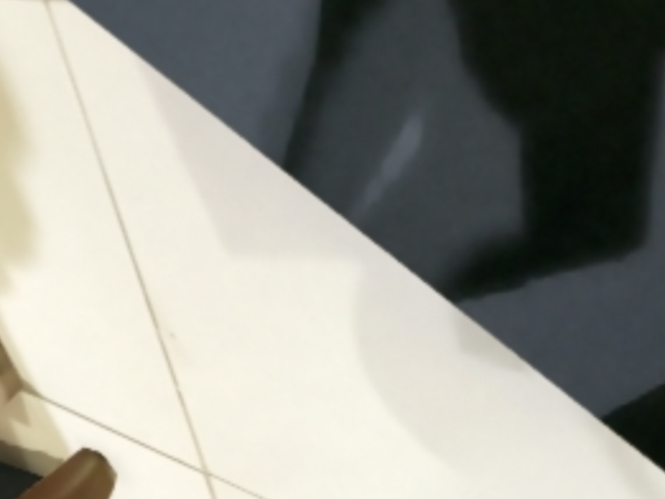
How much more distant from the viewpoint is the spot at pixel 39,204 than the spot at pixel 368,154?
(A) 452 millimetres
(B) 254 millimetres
(B) 254 millimetres
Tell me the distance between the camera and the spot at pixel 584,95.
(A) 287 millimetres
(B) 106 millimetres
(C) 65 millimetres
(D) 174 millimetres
(C) 65 millimetres
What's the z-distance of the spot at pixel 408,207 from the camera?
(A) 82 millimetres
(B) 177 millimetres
(A) 82 millimetres
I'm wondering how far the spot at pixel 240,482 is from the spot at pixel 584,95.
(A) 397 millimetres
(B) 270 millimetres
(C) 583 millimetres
(A) 397 millimetres
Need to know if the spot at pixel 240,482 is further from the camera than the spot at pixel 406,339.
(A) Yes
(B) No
(A) Yes
